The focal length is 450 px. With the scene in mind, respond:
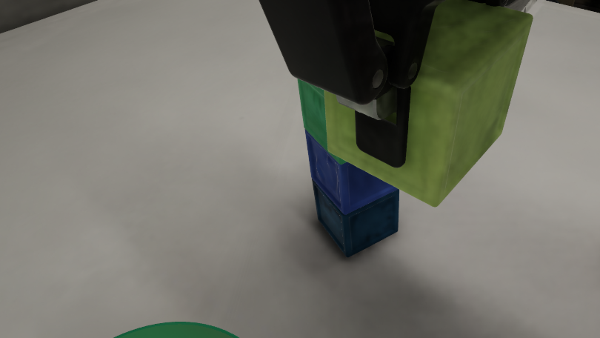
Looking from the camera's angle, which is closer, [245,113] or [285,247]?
[285,247]

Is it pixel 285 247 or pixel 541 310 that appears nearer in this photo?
pixel 541 310

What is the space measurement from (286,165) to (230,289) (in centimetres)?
15.7

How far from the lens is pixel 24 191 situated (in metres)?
0.511

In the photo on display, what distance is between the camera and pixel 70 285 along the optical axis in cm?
40.7

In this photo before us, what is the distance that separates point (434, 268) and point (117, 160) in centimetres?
37.2

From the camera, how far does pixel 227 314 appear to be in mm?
364

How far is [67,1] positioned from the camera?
0.914m

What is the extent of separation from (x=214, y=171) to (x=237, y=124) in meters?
0.085

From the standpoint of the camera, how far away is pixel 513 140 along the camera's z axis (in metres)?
0.477

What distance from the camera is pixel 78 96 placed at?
656 millimetres

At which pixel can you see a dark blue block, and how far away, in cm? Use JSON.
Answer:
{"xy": [360, 225], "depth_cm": 37.3}

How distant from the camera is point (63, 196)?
19.56 inches

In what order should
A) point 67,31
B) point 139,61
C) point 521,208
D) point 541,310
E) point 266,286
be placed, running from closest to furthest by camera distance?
point 541,310
point 266,286
point 521,208
point 139,61
point 67,31

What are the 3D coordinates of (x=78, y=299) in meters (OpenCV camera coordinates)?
(-0.187, 0.111, 0.393)

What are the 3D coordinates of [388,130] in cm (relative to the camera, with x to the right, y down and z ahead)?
(3.1, -1.3, 15.7)

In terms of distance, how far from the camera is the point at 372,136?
0.165m

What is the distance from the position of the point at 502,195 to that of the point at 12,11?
90.3 centimetres
